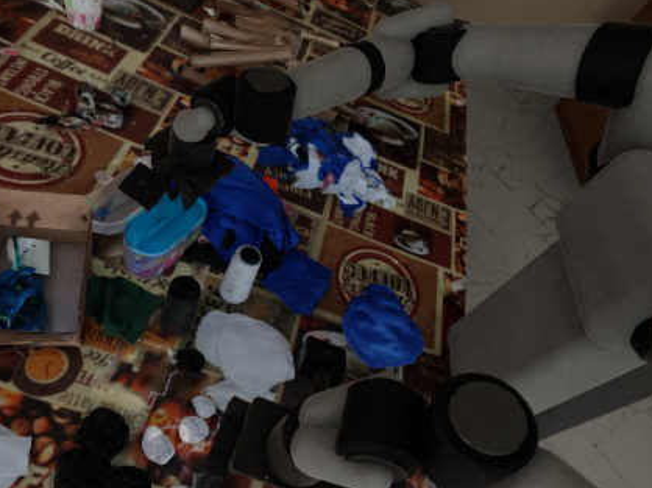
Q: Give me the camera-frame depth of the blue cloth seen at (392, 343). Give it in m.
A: 0.807
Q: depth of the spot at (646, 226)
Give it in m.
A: 0.486
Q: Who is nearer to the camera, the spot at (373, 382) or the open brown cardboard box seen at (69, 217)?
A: spot at (373, 382)
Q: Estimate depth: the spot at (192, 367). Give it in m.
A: 0.663
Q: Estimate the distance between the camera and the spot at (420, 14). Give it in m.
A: 0.645
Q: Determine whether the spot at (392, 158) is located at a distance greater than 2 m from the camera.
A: no
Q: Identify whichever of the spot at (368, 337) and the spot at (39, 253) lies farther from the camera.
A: spot at (368, 337)
